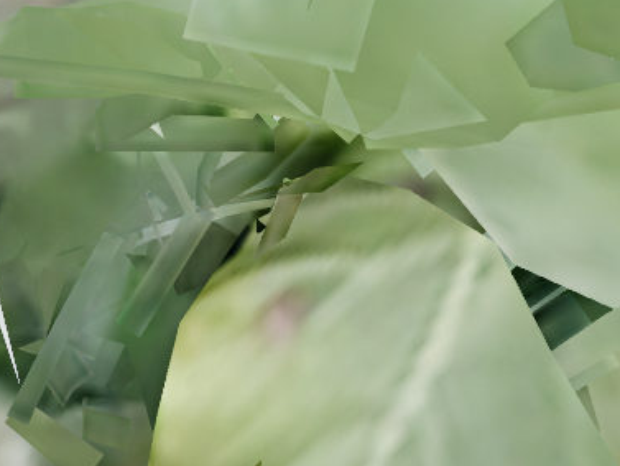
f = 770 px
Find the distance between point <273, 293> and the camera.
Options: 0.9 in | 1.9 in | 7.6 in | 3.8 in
7.6 in
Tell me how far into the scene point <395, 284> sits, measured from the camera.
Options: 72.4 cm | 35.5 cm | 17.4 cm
17.4 cm
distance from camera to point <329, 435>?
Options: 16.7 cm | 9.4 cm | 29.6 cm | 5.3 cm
16.7 cm
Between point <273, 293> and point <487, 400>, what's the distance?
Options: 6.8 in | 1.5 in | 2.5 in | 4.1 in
2.5 in
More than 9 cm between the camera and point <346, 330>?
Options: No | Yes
Yes
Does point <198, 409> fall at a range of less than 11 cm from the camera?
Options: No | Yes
No
